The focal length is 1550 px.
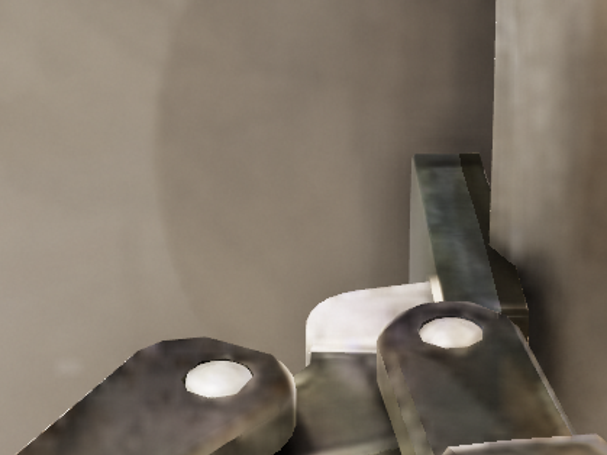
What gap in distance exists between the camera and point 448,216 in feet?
0.48

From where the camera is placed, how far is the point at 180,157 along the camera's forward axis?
7.27 inches

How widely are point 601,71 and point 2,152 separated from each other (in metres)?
0.09

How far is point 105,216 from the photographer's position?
190 millimetres

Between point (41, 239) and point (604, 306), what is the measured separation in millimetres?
81

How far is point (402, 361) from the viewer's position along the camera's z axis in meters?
0.12

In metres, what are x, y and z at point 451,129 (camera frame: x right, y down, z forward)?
(0.017, -0.012, 0.182)

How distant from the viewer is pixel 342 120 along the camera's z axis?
182mm

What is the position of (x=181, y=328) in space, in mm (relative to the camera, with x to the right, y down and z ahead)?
(-15, 13, 195)

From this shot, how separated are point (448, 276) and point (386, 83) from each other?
4.8 centimetres

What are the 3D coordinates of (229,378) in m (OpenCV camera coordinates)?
(-0.005, 0.011, 0.116)

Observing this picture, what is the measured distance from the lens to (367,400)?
0.12 m

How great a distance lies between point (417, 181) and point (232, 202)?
0.04 metres

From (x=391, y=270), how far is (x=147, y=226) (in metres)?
0.03

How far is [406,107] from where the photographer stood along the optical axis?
7.11 inches

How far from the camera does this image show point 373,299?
0.14 m

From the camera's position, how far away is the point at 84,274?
7.64 inches
